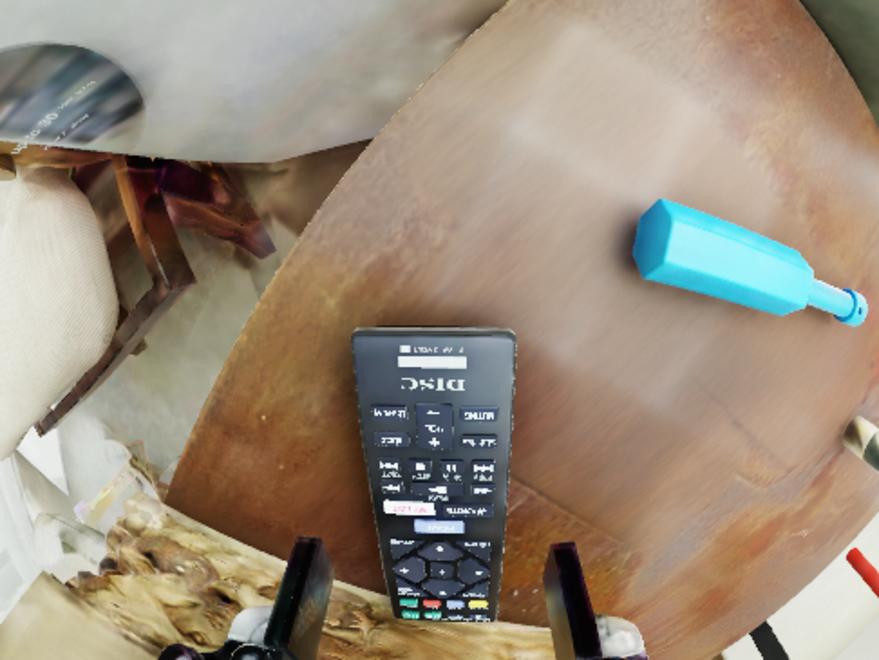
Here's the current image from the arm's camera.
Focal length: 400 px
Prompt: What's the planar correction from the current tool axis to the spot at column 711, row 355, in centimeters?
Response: right 9.8, then up 4.6

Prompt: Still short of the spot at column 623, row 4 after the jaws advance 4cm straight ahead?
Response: yes

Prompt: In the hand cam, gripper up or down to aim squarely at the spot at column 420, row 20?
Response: up

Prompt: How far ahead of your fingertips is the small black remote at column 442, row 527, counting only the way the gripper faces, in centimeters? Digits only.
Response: 0.9

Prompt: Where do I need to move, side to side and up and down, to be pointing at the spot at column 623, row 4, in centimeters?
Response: right 5.9, then up 16.3

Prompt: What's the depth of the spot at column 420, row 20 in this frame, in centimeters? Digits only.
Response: 19.8

